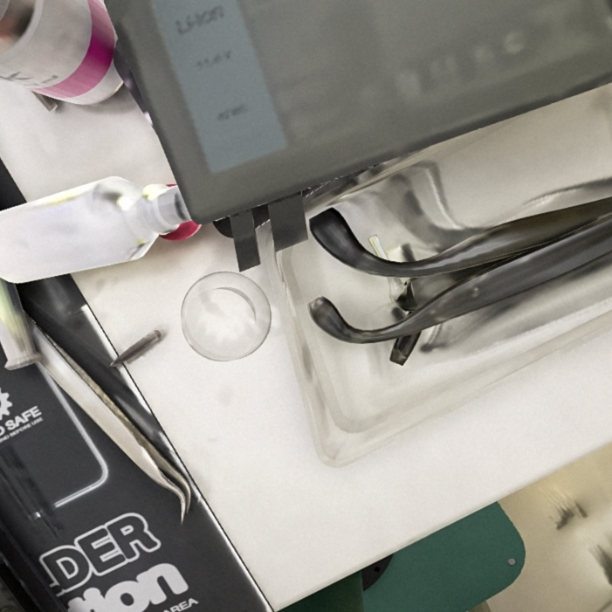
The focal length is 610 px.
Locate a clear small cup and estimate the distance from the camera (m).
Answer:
(236, 325), 0.256 m

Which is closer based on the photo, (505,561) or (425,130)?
(425,130)

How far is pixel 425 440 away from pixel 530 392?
49mm

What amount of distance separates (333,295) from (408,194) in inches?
2.00

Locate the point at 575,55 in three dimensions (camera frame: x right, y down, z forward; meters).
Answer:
(0.080, -0.074, 0.183)

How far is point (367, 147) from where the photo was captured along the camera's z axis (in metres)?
0.189

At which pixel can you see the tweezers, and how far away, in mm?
[126,432], 257 mm

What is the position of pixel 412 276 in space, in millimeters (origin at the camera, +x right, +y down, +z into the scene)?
(42, -12, 240)

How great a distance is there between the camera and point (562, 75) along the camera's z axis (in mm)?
184

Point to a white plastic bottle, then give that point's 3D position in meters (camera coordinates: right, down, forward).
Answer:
(111, 234), at (-0.065, -0.024, 0.205)

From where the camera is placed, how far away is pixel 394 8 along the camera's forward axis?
0.596ft

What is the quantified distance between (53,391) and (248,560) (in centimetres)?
11.7

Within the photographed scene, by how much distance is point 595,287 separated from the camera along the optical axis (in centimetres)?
25.0

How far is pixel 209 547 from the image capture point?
277 mm

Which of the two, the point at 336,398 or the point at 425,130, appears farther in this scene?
the point at 336,398

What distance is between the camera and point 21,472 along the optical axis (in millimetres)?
273

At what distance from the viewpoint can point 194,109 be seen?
18.9 centimetres

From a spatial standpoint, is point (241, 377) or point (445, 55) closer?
point (445, 55)

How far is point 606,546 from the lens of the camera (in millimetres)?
1180

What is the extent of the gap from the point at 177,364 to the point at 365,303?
85 millimetres
